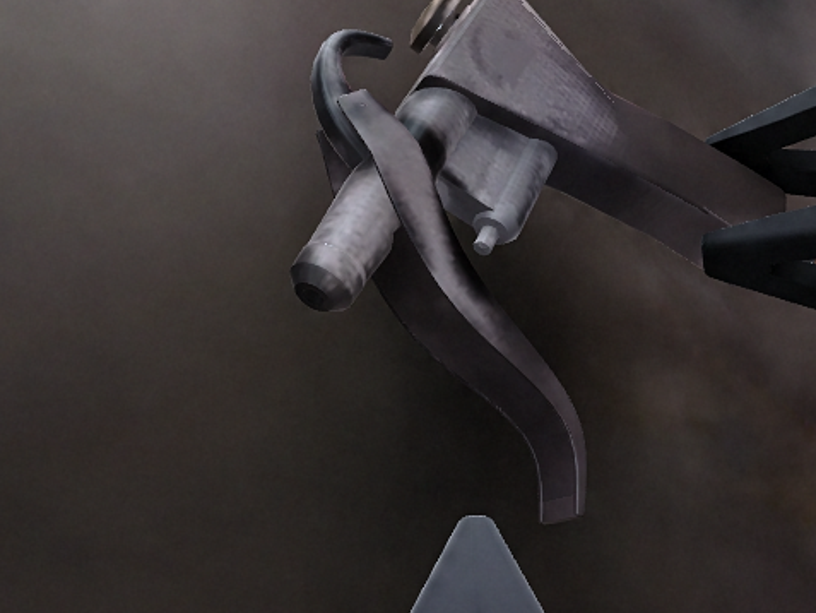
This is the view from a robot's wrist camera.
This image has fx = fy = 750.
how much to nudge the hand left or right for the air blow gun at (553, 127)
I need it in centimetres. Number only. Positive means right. 1.6
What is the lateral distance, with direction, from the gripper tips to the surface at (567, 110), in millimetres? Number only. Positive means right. 19
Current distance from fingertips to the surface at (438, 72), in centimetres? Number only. 8.6
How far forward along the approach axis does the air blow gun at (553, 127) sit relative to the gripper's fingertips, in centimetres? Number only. 6.8
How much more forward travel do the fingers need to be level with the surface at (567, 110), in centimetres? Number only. 7.4
